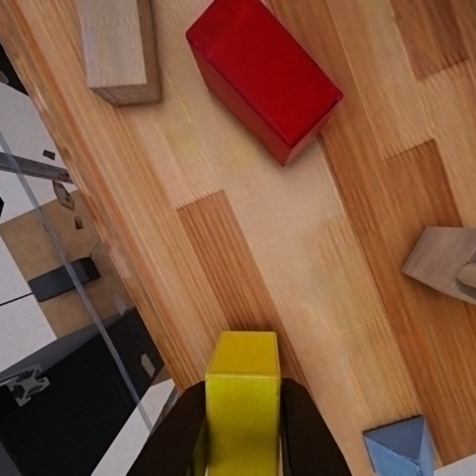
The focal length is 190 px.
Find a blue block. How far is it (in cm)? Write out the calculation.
Location: (398, 450)
Edges: (370, 462), (431, 444)
Size in the image = sqrt((431 - 370)^2 + (462 - 444)^2) = 64 px
True size: about 3.9 cm
Depth = focal length * true size / size in the image = 190 * 3.9 / 64 = 11.6 cm
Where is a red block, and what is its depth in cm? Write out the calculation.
Location: (253, 42)
Edges: (225, 106), (296, 40)
Size in the image = sqrt((296 - 225)^2 + (106 - 40)^2) = 97 px
True size: about 4.1 cm
Depth = focal length * true size / size in the image = 190 * 4.1 / 97 = 8.0 cm
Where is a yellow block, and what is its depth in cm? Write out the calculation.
Location: (232, 412)
Edges: (205, 403), (279, 403)
Size in the image = 279 - 205 = 74 px
True size: about 2.7 cm
Depth = focal length * true size / size in the image = 190 * 2.7 / 74 = 6.9 cm
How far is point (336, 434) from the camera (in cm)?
12.4
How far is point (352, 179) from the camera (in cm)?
10.9
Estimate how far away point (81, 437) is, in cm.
27.5
